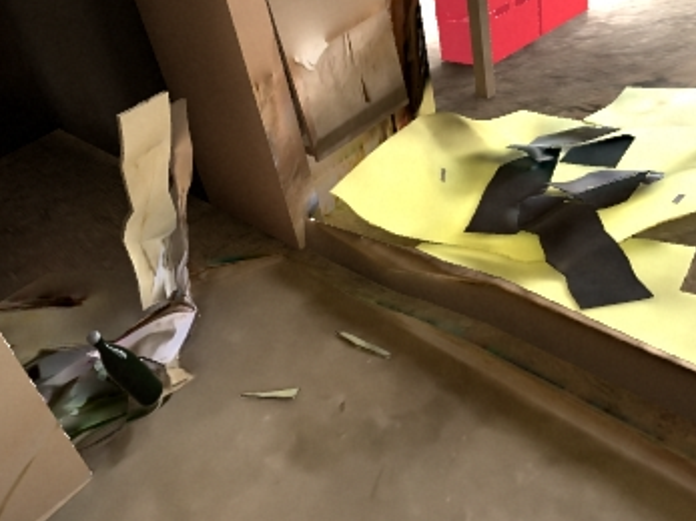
Question: Estimate, in the real 3D scene, the distance from the black fabric offcuts at pixel (500, 211) to the spot at pixel (404, 127).
Answer: It's about 53 cm.

Question: How far off is the spot at pixel (648, 127) from whoever took this picture?
Answer: It's about 228 cm away.

Question: Tell me how far into the scene the yellow sheets at pixel (430, 205) sits, measured from the camera.
Answer: Estimated at 208 cm.

Question: Find how much deeper the spot at pixel (404, 127) is than the spot at pixel (167, 113) in this image.
Answer: Roughly 78 cm.

Question: Tell me how far into the scene the black fabric offcuts at pixel (500, 211) sits, measured from the camera.
Answer: Its depth is about 201 cm.

Question: How far away does the spot at pixel (590, 93) sit from the point where this was shot?
Answer: Maybe 260 cm.

Question: How far does the camera sit from the spot at pixel (155, 399)?
Answer: Estimated at 159 cm.

Question: How much distance separates the camera from the spot at pixel (678, 445)?
Answer: The depth is 134 cm.

